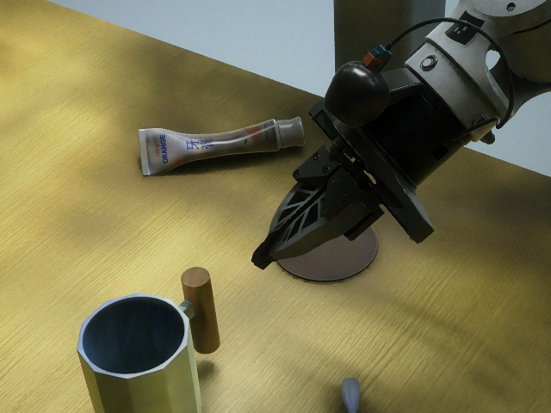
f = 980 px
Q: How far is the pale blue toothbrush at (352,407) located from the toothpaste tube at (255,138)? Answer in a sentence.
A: The distance is about 13.6 inches.
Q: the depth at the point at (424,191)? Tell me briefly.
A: About 38.4 inches.
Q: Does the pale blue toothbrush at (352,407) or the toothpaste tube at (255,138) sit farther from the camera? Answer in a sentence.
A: The toothpaste tube is further away.
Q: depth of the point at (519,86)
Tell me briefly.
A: Looks like 27.4 inches.
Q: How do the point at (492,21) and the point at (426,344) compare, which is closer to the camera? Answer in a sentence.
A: The point at (492,21) is nearer.
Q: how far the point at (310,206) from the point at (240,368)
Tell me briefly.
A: Somewhere around 7.6 inches.
